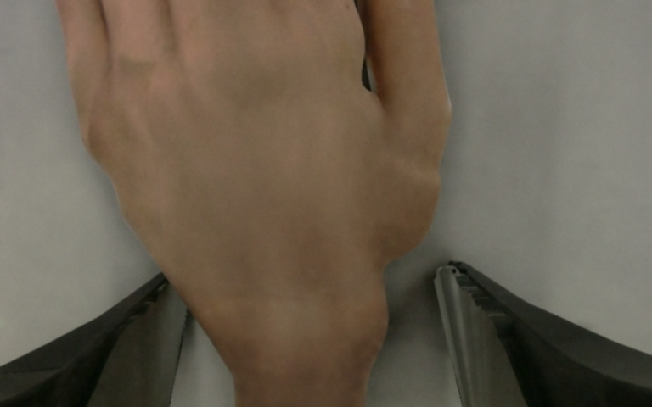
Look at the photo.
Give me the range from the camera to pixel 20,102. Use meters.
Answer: 0.147m or so.
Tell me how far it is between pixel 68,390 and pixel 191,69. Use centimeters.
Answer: Best guess: 6.3cm.
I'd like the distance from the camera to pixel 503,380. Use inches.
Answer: It's 4.0in away.
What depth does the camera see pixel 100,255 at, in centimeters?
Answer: 15.5cm from the camera.
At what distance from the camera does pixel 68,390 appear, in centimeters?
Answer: Pixel 68,390 sits about 8.8cm away.
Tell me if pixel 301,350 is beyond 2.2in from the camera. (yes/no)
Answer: Yes
